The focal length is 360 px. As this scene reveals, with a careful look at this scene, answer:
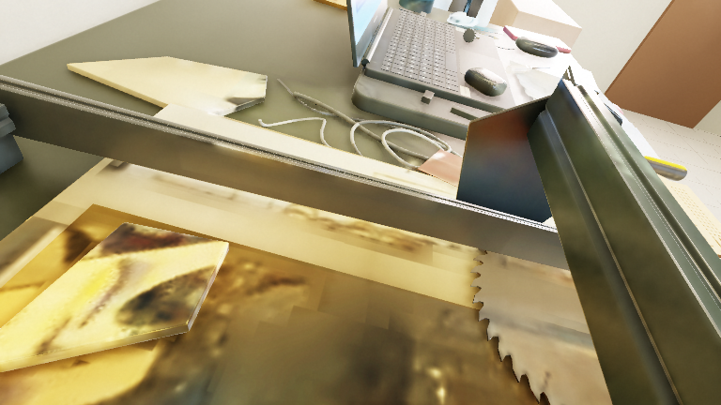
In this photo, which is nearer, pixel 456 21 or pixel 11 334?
pixel 11 334

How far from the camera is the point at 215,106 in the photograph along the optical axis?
398 millimetres

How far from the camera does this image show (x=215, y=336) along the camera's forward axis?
0.682ft

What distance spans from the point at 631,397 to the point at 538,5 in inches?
96.24

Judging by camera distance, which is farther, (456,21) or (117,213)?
(456,21)

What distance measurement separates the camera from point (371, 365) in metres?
0.216

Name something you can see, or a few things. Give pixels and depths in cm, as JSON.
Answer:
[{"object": "reddish-brown sandpaper sheet", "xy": [448, 161], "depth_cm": 40.6}, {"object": "black laser engraver machine", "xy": [552, 147], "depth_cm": 19.9}]

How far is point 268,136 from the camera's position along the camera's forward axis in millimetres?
363

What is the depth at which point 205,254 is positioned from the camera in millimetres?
232

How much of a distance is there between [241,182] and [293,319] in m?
0.112

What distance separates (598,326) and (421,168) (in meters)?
0.265

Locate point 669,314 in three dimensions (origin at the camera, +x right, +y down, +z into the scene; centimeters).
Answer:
(8.7, 3.2, 10.2)

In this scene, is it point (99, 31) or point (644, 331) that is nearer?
point (644, 331)

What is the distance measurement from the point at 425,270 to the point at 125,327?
198mm

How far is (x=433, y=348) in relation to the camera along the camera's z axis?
232mm

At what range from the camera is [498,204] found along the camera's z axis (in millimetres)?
288

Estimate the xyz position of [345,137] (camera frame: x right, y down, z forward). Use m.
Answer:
(-0.017, -0.077, 0.426)

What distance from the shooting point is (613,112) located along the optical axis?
8.96 inches
